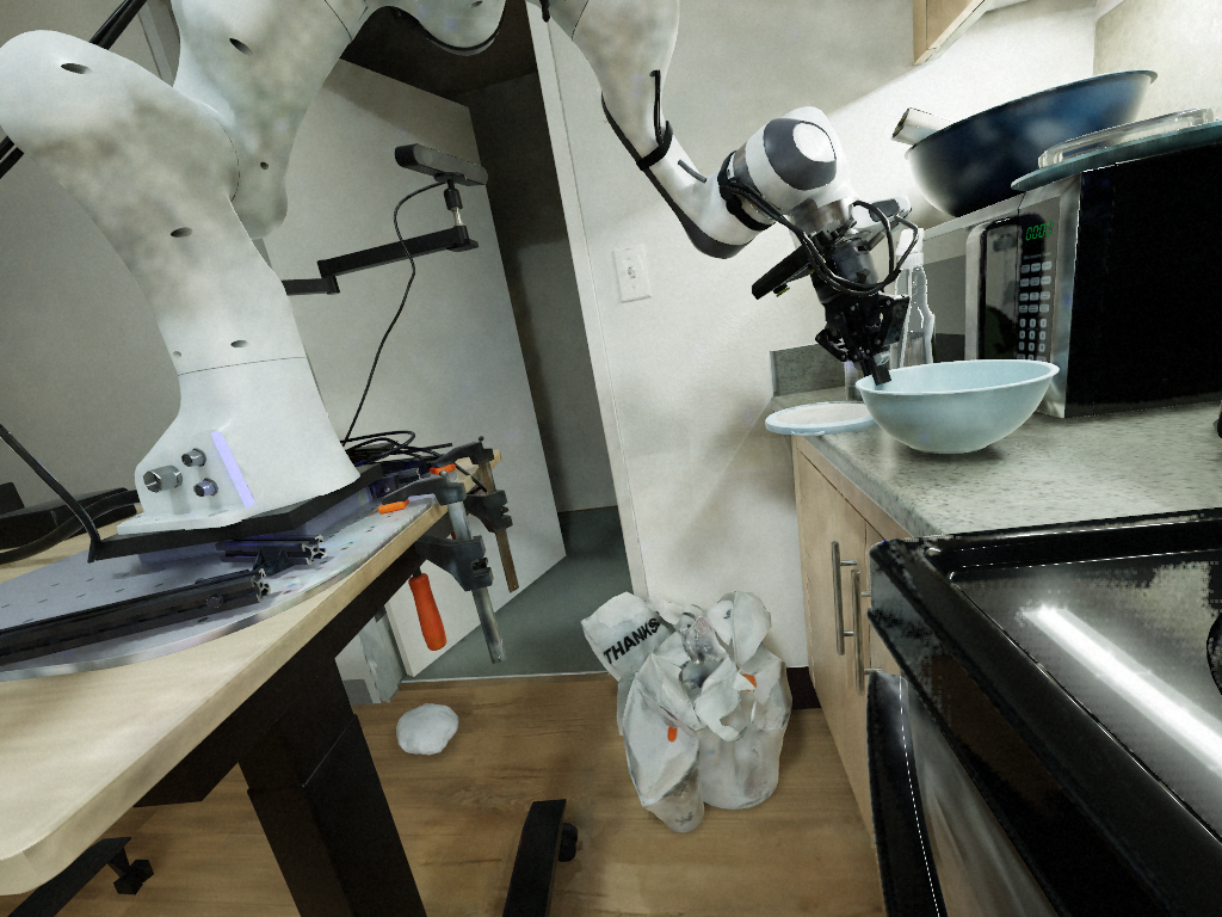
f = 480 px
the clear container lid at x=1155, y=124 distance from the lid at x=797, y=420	47.2 centimeters
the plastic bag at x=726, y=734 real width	38.1 centimeters
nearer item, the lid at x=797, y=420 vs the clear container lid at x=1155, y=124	the clear container lid
